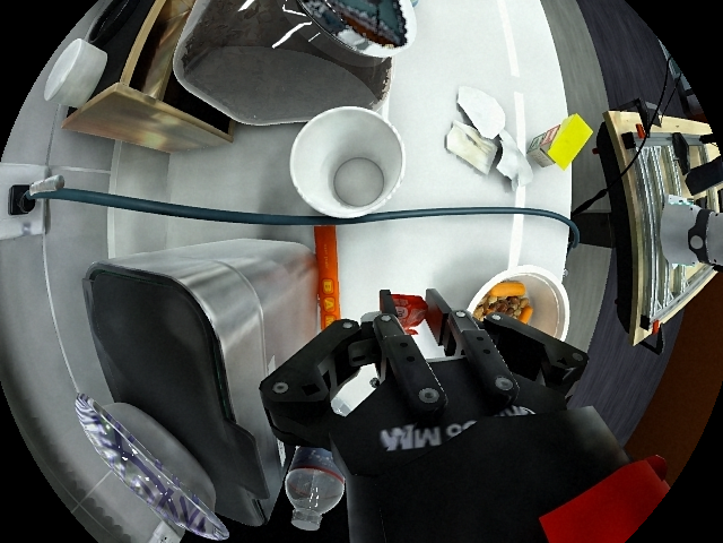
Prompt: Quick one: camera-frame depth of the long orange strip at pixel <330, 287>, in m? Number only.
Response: 0.312

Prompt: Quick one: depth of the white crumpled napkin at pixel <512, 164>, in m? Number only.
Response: 0.249

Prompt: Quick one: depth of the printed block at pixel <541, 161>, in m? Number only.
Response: 0.256

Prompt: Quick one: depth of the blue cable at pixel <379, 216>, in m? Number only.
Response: 0.247

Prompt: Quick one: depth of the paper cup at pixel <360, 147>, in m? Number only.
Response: 0.248

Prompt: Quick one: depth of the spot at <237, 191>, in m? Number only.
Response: 0.304

